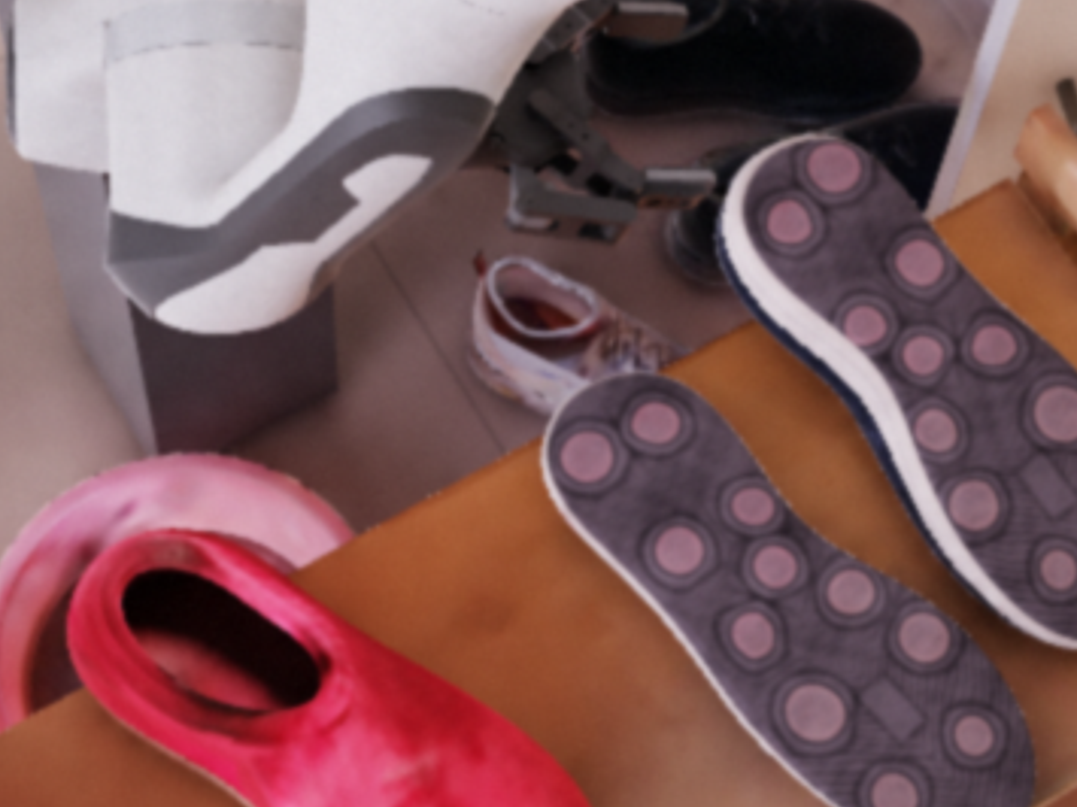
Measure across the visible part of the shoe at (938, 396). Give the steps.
Physical size ≈ 8.5 cm
Endpoints: (871, 448), (1029, 327)
Size in pixels = √((1029 - 871)² + (448 - 327)²) = 199 px
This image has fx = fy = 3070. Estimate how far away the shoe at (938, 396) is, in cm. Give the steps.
Distance from the camera = focal length · physical size / size in pixels = 3070 · 8.5 / 199 = 131.1 cm
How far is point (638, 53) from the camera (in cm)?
221.5
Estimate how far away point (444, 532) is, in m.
1.32
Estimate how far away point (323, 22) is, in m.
1.15
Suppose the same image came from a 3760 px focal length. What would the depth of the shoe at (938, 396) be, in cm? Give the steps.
Distance from the camera = focal length · physical size / size in pixels = 3760 · 8.5 / 199 = 160.6 cm
